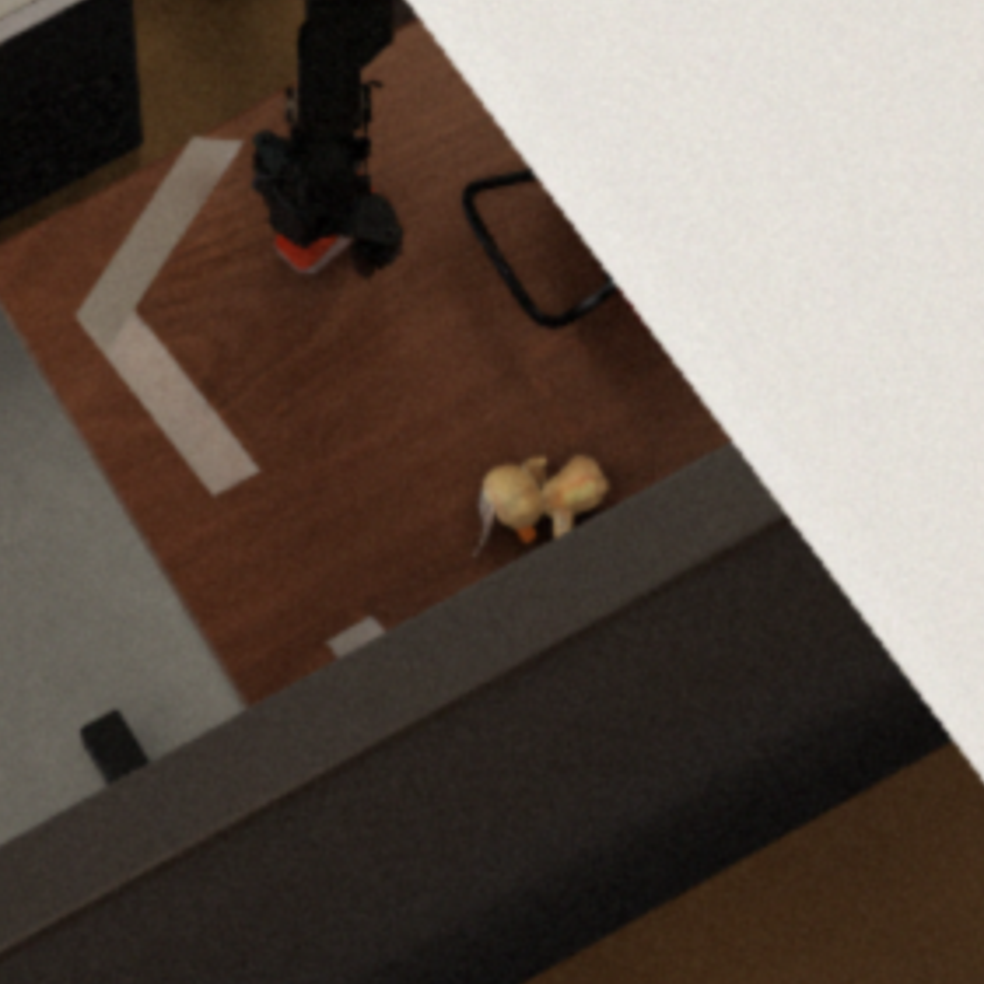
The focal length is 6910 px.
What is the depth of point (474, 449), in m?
3.884
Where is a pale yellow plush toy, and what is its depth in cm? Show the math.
Pixel: (565, 495)
Edges: (480, 512), (608, 484)
Size in the image = sqrt((608 - 480)^2 + (512 - 484)^2) = 131 px
Actual size ≈ 7.3 cm
Depth = focal length * actual size / size in the image = 6910 * 7.3 / 131 = 385.1 cm
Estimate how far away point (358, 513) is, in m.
3.871
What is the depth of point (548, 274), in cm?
392.2
